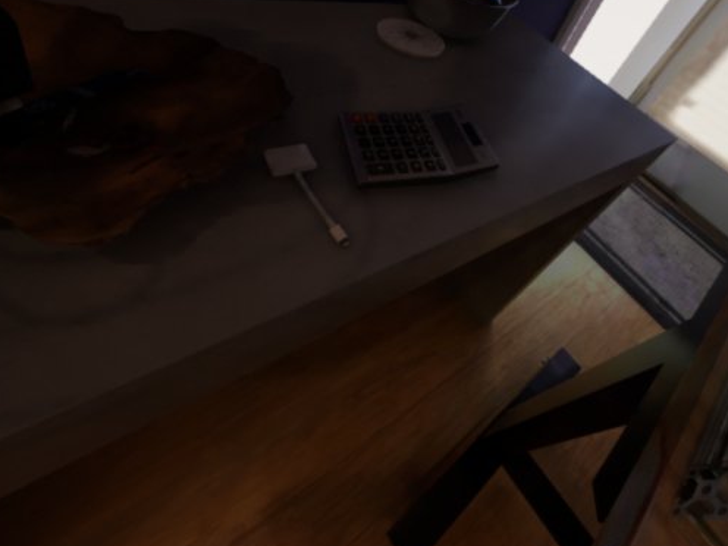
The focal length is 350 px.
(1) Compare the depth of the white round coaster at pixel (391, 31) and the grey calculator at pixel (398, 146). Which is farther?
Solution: The white round coaster.
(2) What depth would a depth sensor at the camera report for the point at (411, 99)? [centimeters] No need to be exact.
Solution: 39 centimetres.
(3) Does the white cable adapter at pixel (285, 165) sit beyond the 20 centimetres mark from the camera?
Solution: Yes.
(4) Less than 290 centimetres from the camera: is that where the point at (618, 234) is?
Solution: Yes.
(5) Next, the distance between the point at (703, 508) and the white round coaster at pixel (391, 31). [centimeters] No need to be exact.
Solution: 58 centimetres.
